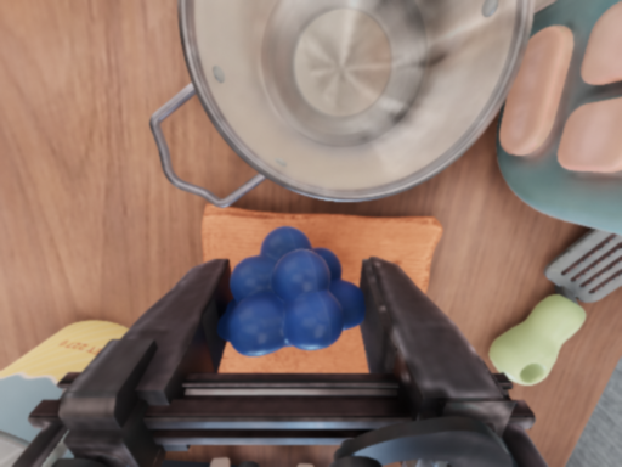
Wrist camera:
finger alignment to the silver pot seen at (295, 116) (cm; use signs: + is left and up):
[0.1, 5.5]
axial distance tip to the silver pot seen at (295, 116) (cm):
3.7
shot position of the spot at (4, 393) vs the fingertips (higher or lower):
lower
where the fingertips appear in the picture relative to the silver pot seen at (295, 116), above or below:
below
